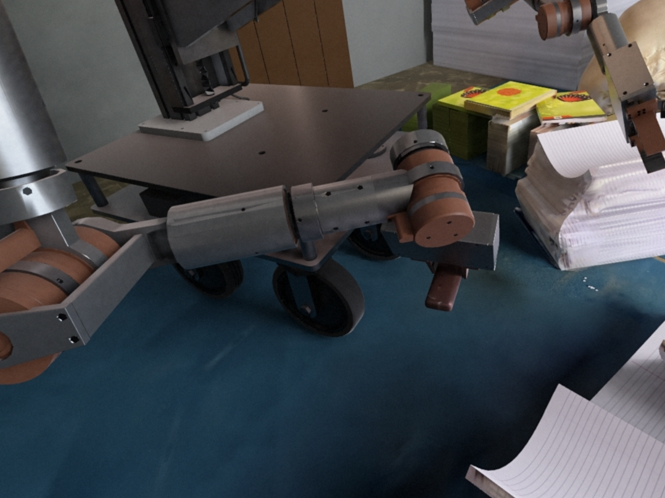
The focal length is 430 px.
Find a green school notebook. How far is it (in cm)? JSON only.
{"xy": [557, 112], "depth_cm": 122.4}
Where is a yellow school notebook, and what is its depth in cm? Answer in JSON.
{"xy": [508, 100], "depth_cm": 126.6}
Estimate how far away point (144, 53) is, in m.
0.779
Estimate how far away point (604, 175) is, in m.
0.808
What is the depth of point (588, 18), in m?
0.700
